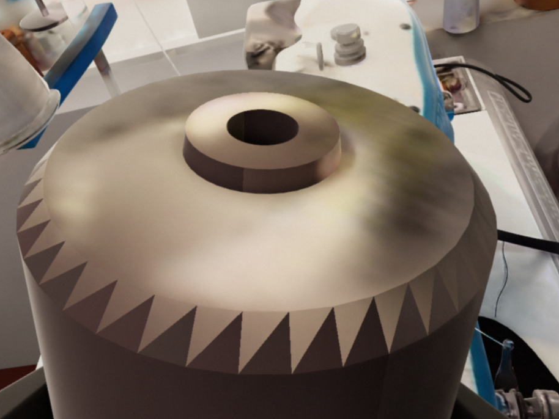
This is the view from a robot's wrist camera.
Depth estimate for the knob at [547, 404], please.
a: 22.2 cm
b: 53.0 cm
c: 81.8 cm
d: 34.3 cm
a

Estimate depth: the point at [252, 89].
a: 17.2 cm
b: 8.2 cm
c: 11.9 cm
b

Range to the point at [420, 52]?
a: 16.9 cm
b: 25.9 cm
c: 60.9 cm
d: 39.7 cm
d

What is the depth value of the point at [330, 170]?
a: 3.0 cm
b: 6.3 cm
b

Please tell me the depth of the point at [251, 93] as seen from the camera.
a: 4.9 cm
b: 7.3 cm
b

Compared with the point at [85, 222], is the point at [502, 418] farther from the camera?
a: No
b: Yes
b

